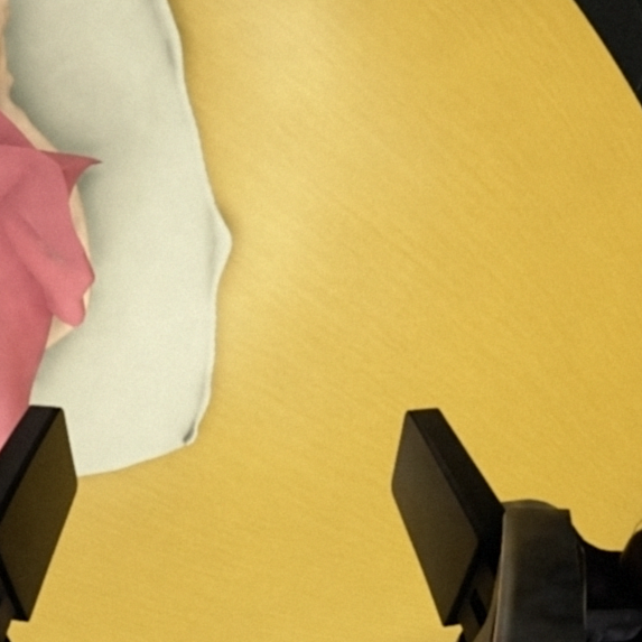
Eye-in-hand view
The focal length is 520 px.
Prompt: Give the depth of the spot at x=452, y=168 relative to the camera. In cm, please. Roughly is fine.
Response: Close to 27 cm.

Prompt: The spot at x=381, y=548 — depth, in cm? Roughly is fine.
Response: I'd estimate 37 cm.

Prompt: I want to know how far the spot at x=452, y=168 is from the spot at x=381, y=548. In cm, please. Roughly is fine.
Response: Roughly 27 cm.

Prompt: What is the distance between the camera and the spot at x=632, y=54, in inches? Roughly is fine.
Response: 38 in or so.

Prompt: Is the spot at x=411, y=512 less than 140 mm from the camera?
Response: yes

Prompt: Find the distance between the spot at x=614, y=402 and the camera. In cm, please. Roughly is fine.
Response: Close to 42 cm.

